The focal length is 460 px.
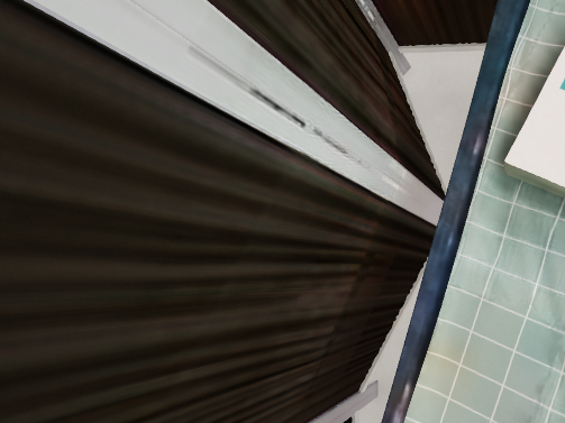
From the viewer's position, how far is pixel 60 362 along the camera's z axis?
34.5 centimetres

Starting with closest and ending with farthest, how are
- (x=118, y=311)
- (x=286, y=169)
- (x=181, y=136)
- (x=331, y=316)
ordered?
(x=181, y=136), (x=118, y=311), (x=286, y=169), (x=331, y=316)

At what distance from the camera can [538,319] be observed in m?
0.477

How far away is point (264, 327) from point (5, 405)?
0.291m

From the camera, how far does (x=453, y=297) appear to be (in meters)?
0.518

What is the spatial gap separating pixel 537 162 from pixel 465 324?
0.652 feet

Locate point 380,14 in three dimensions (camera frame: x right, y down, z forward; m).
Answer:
(0.241, -0.488, 1.087)

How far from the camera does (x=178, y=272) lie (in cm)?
39.7

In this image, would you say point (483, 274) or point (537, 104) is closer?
point (537, 104)

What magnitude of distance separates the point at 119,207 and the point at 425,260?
93.1 cm

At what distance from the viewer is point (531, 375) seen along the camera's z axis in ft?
1.561

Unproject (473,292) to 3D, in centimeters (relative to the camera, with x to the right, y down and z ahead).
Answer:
(21.9, 9.3, 51.4)

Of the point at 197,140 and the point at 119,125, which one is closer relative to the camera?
the point at 119,125

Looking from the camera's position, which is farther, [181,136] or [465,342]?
[465,342]

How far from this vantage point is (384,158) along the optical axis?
23.78 inches

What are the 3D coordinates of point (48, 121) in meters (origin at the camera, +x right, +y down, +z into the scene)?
(-0.122, -0.048, 0.256)

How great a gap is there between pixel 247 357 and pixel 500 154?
0.388 meters

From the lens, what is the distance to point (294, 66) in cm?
41.3

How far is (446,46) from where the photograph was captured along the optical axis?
1163mm

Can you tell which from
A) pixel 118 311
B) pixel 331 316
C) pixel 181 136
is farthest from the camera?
pixel 331 316

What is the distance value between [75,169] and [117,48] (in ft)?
0.244

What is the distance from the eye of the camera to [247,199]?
425 millimetres

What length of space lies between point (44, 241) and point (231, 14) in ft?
0.629
